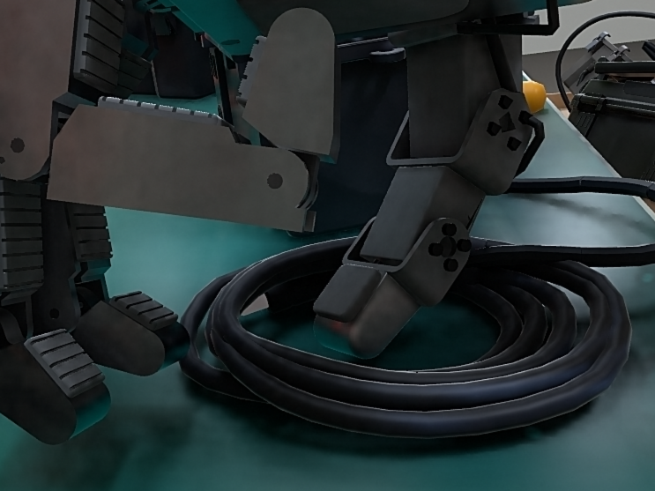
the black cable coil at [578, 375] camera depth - 22 cm
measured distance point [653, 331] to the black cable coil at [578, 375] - 5 cm
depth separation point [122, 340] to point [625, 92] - 67 cm
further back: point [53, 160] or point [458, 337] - point [458, 337]
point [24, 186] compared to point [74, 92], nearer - point [74, 92]
